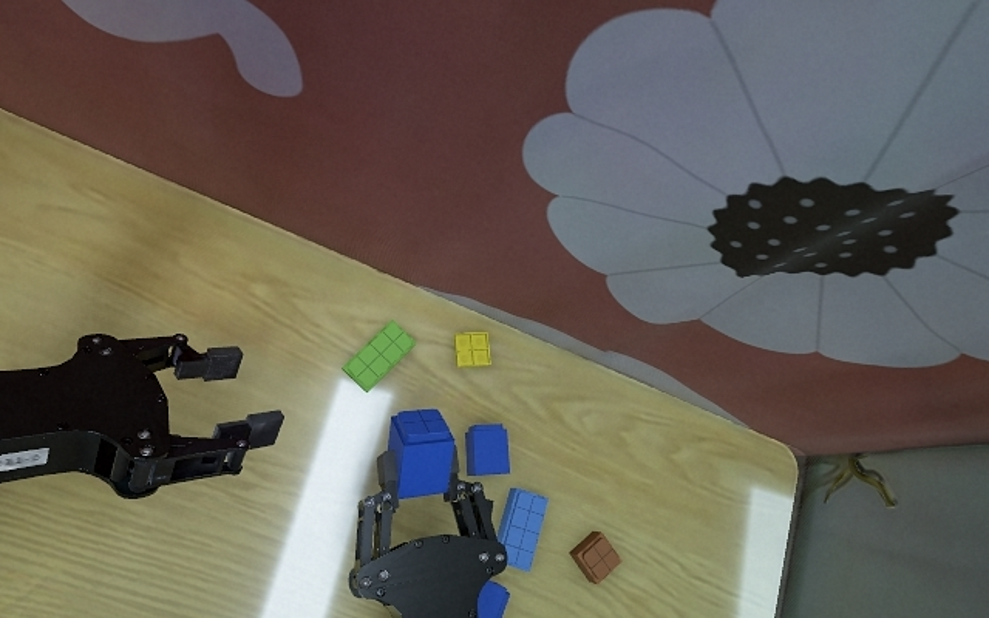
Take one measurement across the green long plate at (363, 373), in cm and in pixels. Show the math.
Real size ≈ 6.3 cm
Edge pixels: (354, 381), (404, 330)
Size in pixels = sqrt((404 - 354)^2 + (381 - 330)^2) = 71 px
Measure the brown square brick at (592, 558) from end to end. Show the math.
Real size ≈ 3.7 cm
Edge pixels: (579, 569), (611, 545)
Size in pixels = sqrt((611 - 579)^2 + (569 - 545)^2) = 40 px
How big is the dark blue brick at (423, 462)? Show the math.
Real size ≈ 5.2 cm
Edge pixels: (416, 409), (428, 495)
Size in pixels = sqrt((428 - 416)^2 + (495 - 409)^2) = 87 px
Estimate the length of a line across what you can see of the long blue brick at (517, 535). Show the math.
Real size ≈ 6.3 cm
Edge pixels: (510, 565), (529, 491)
Size in pixels = sqrt((529 - 510)^2 + (565 - 491)^2) = 76 px
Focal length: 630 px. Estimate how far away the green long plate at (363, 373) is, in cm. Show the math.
Distance = focal length * real size / size in pixels = 630 * 6.3 / 71 = 55.9 cm
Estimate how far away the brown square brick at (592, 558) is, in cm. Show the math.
Distance = focal length * real size / size in pixels = 630 * 3.7 / 40 = 58.3 cm
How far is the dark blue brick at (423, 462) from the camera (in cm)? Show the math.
Distance = focal length * real size / size in pixels = 630 * 5.2 / 87 = 37.7 cm
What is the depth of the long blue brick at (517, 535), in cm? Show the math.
Distance = focal length * real size / size in pixels = 630 * 6.3 / 76 = 52.2 cm
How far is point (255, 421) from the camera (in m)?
0.32
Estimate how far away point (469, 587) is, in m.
0.36
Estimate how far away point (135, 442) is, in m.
0.27
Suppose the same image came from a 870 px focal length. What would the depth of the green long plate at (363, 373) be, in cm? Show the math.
Distance = focal length * real size / size in pixels = 870 * 6.3 / 71 = 77.2 cm
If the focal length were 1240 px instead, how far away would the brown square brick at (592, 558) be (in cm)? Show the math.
Distance = focal length * real size / size in pixels = 1240 * 3.7 / 40 = 114.7 cm
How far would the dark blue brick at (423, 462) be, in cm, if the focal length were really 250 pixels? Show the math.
Distance = focal length * real size / size in pixels = 250 * 5.2 / 87 = 14.9 cm
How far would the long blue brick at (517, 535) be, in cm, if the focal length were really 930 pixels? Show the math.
Distance = focal length * real size / size in pixels = 930 * 6.3 / 76 = 77.1 cm
